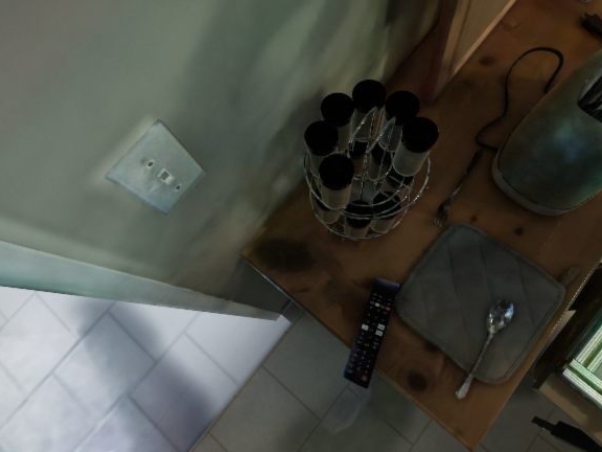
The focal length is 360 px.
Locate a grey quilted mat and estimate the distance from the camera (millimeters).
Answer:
(453,295), 608 millimeters

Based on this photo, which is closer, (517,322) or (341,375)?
(517,322)

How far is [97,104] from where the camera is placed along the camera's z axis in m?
0.263

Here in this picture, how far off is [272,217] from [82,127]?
0.451 meters

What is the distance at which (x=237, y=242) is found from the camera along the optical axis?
0.641 m

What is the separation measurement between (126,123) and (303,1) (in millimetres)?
222

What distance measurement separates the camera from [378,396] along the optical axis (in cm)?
138.7

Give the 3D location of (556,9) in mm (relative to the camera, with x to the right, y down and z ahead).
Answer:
(530, -447, 747)

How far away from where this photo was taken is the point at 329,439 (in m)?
1.364

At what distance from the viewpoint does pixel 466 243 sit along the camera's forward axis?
0.629m

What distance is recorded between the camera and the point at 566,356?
26.65 inches

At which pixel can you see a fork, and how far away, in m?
[444, 205], 0.661 m

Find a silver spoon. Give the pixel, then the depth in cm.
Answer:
(499, 314), 59.0 cm

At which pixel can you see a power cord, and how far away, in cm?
(559, 53), 68.0 cm

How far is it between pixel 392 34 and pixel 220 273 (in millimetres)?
514

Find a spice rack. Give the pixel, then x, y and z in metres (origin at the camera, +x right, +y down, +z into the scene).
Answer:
(369, 190), at (0.129, -0.066, 0.683)

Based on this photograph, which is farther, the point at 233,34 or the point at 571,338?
the point at 571,338

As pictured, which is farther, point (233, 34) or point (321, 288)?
point (321, 288)

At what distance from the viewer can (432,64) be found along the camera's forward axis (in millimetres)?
633

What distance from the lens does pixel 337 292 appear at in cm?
64.6

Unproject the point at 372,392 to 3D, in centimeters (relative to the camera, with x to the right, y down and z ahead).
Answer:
(27.6, 64.3, 139.2)

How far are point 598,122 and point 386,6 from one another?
329mm
